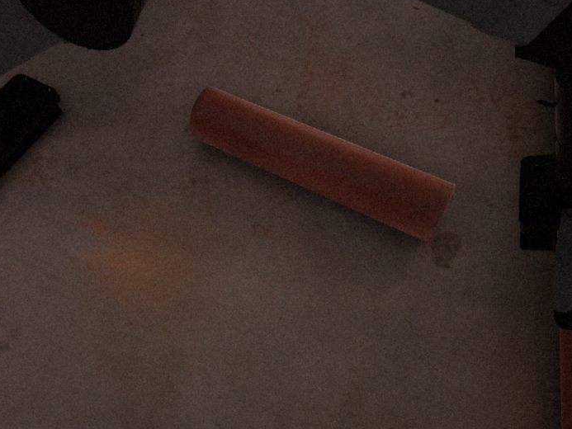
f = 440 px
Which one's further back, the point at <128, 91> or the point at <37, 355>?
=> The point at <128, 91>.
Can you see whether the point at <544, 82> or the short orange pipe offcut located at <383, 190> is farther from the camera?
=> The point at <544, 82>.
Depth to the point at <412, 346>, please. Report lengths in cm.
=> Around 39 cm.
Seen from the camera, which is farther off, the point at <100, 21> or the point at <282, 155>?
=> The point at <282, 155>.
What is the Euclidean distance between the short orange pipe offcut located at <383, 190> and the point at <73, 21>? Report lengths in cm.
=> Around 28 cm.
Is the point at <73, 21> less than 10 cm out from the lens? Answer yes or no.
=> No.
